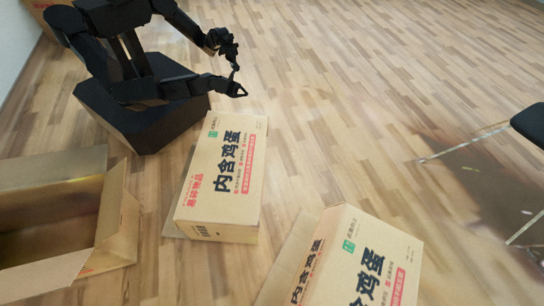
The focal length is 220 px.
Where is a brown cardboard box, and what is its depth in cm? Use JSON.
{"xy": [231, 178], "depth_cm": 96.4}
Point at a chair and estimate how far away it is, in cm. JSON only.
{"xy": [534, 120], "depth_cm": 111.6}
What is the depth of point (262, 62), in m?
2.011
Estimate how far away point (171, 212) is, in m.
1.156
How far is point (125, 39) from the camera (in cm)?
112.8
